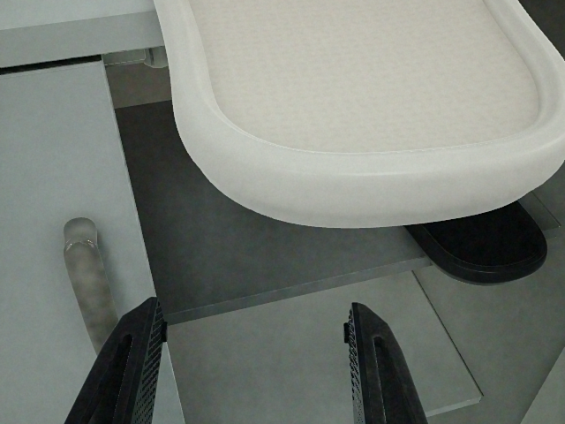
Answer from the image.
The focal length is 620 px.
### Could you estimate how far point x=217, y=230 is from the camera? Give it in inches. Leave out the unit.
17.5

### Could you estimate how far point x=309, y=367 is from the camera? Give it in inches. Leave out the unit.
25.2

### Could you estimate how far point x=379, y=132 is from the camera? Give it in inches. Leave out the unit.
4.4

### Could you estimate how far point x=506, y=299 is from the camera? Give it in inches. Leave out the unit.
21.3

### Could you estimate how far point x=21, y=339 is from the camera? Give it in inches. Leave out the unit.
9.9

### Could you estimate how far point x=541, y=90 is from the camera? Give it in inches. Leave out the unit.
4.6

